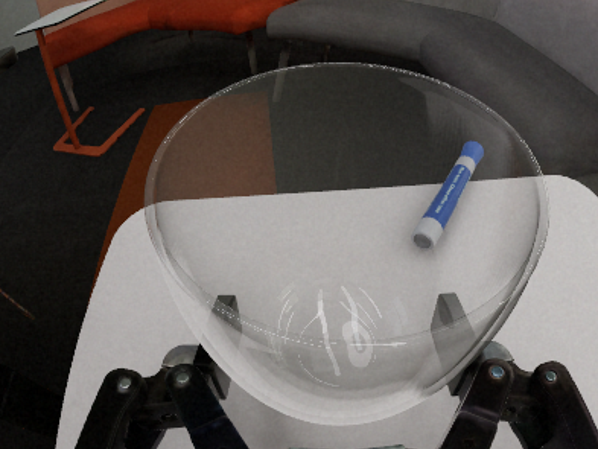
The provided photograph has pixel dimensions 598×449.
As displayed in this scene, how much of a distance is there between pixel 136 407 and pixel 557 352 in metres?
0.205

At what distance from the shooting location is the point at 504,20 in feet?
3.984

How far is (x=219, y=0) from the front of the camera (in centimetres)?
131.8

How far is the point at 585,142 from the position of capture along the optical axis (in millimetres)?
572

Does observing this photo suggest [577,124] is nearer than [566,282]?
No

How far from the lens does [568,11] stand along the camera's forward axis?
0.791 meters

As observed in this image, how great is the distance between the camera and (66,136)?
145.7 cm

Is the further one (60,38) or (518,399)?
(60,38)

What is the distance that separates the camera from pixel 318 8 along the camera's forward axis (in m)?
1.182

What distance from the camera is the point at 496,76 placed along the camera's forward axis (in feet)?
2.540

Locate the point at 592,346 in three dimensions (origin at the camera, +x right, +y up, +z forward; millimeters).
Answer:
(174, -82, 142)

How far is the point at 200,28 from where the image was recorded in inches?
54.54

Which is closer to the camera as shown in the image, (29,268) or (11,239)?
(29,268)

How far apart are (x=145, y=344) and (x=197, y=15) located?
160.5 cm

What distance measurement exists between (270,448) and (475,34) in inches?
54.59

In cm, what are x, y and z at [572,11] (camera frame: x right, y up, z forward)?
(101.2, 75.2, 76.8)

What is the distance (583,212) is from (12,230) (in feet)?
5.400
